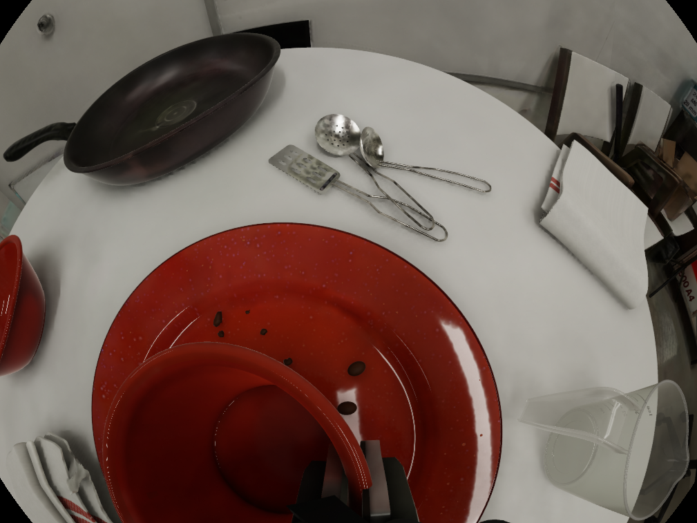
Does the clear measuring cup @ (599, 459) appear closer to the camera than the white cloth @ (619, 224) in this picture?

yes

Next, the distance between the silver slotted spoon @ (347, 127) and the black frying pan @ (209, 72). (Unit: cm)

29.6 cm

Next, the distance between the white cloth @ (619, 224) and the clear measuring cup @ (599, 459). (Unit: cm)

25.1 cm

